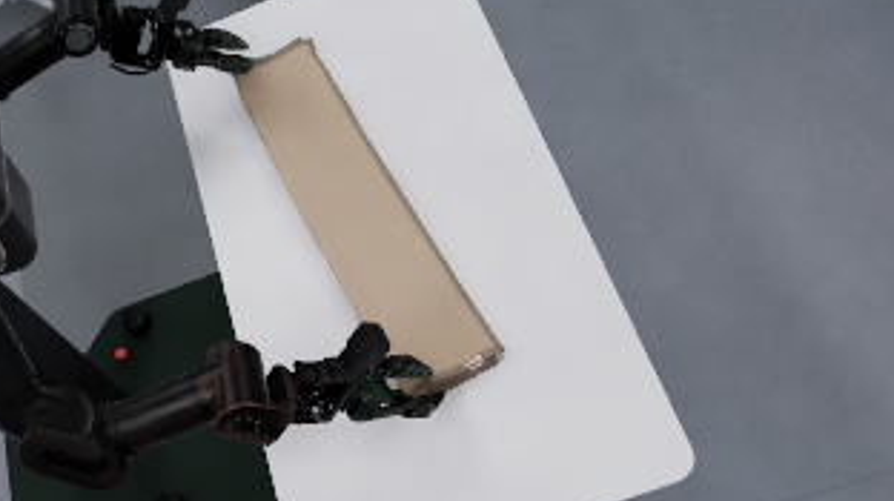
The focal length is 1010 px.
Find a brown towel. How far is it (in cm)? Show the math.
Pixel: (391, 239)
Endpoints: (318, 248), (403, 195)
Apparent size = √((403 - 318)² + (248 - 195)²) = 100 px
Actual size ≈ 17.4 cm
Depth = focal length · actual size / apparent size = 1010 · 17.4 / 100 = 175.7 cm
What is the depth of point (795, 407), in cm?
220.7
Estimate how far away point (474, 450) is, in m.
1.524
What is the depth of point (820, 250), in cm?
234.4
